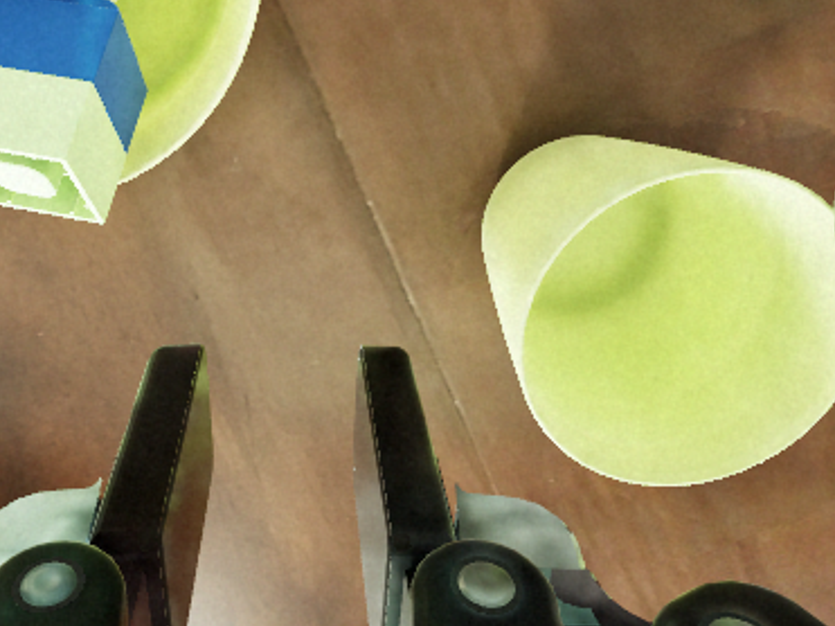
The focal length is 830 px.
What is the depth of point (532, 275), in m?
0.177
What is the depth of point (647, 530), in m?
0.298
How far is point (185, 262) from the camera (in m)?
0.263
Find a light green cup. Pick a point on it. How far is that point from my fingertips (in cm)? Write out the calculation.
Where the fingertips would meet: pixel (281, 403), depth: about 11.4 cm
Light green cup: pixel (631, 305), depth: about 25.5 cm
Ahead = object depth - fingertip depth = 25.5 - 11.4 = 14.1 cm
Right of the fingertips: about 10.4 cm
Down from the fingertips: about -0.7 cm
Distance = sqrt(ahead^2 + right^2 + down^2) = sqrt(14.1^2 + 10.4^2 + (-0.7)^2) = 17.5 cm
